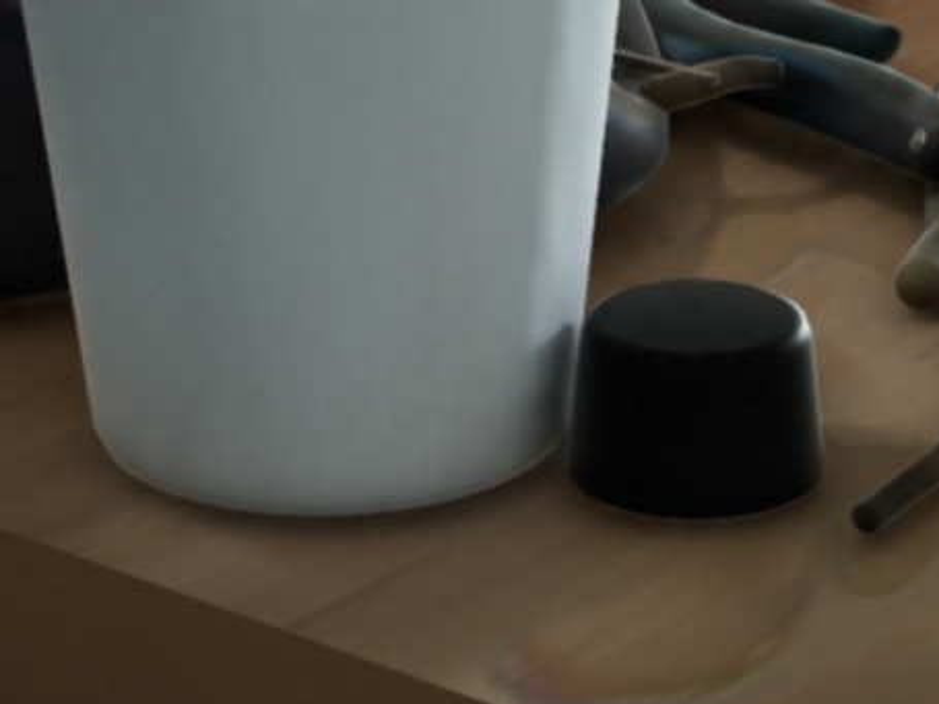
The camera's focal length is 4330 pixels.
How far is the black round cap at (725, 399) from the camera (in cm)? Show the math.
Actual span ≈ 2.8 cm
Opposite edges: (572, 399), (819, 399)
Span in pixels = 819 - 572 = 247 px
Depth = focal length × actual span / span in pixels = 4330 × 2.8 / 247 = 49.1 cm
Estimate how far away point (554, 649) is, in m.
0.450
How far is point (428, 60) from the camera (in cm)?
45.4
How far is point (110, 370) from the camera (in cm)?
48.2
